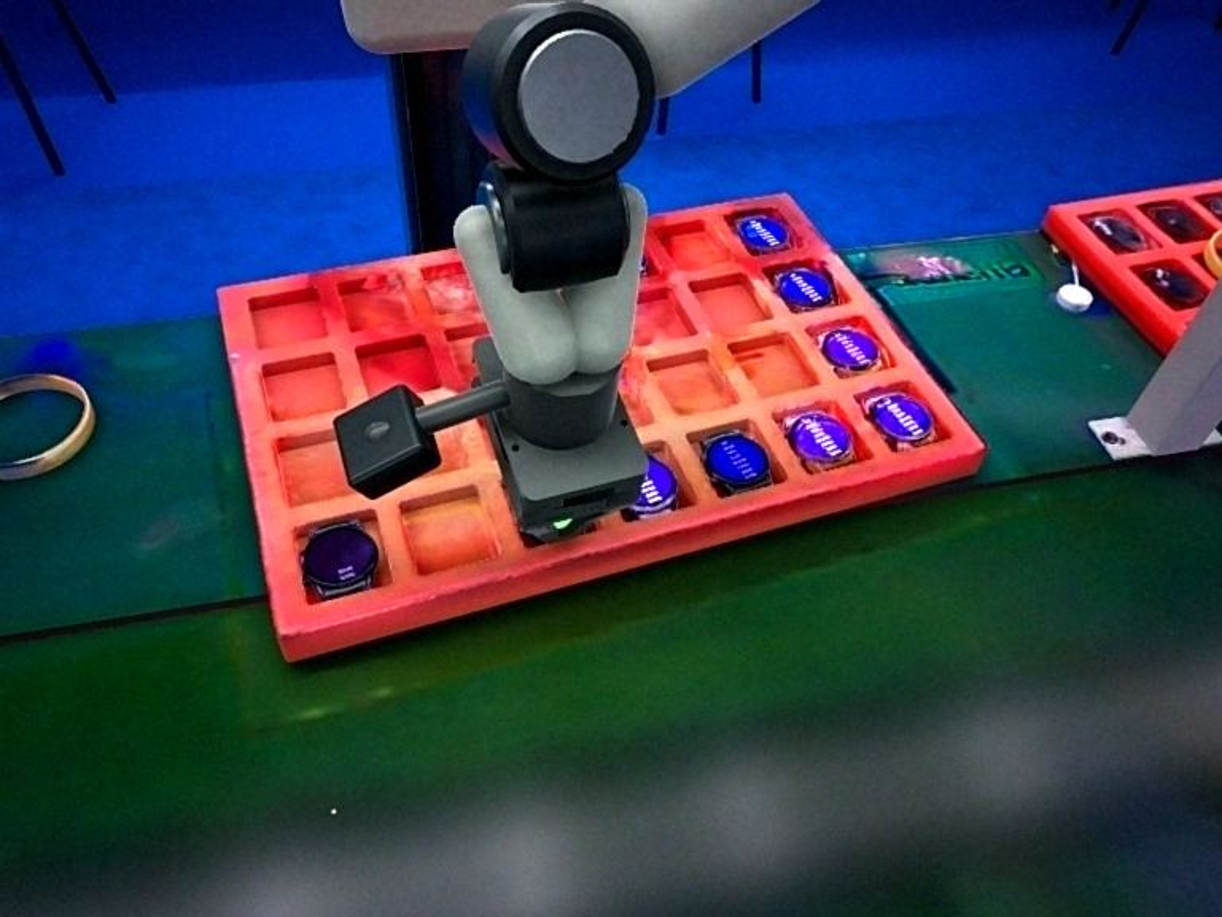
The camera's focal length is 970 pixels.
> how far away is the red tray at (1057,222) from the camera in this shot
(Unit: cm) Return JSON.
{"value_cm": 80.7}
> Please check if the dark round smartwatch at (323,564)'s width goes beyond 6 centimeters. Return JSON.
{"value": false}
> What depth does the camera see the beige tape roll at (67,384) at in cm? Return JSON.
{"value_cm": 63.6}
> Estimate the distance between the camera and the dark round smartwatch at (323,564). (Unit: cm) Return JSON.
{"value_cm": 53.9}
